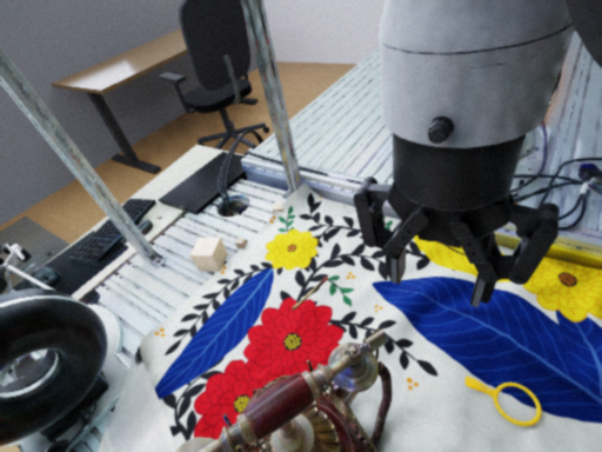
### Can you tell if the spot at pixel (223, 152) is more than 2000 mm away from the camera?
no

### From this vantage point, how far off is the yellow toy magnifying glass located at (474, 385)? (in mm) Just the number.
531

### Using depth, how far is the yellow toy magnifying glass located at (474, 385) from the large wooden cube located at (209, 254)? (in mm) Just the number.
573

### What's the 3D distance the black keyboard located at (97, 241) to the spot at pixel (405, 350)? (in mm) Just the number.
860

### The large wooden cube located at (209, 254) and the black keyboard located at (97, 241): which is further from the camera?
black keyboard

